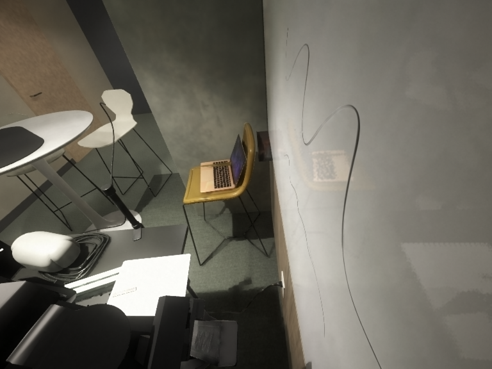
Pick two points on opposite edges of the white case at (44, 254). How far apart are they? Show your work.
Real size ≈ 12.1 cm
Edge pixels: (42, 271), (47, 231)
Size in pixels = √((47 - 42)² + (271 - 231)²) = 40 px
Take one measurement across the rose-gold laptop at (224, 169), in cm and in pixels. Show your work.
Real size ≈ 34.0 cm
Edge pixels: (200, 189), (245, 154)
Size in pixels = √((245 - 200)² + (189 - 154)²) = 57 px
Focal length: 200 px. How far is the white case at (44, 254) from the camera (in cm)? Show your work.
Distance = focal length · real size / size in pixels = 200 · 12.1 / 40 = 60.5 cm
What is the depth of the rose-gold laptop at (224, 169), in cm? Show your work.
Distance = focal length · real size / size in pixels = 200 · 34.0 / 57 = 119.3 cm
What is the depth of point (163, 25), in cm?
98.2
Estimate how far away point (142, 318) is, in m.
0.24
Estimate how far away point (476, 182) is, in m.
0.06
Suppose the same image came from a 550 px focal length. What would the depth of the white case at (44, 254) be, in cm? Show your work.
Distance = focal length · real size / size in pixels = 550 · 12.1 / 40 = 166.4 cm
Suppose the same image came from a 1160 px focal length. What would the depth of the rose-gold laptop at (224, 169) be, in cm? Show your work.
Distance = focal length · real size / size in pixels = 1160 · 34.0 / 57 = 691.9 cm
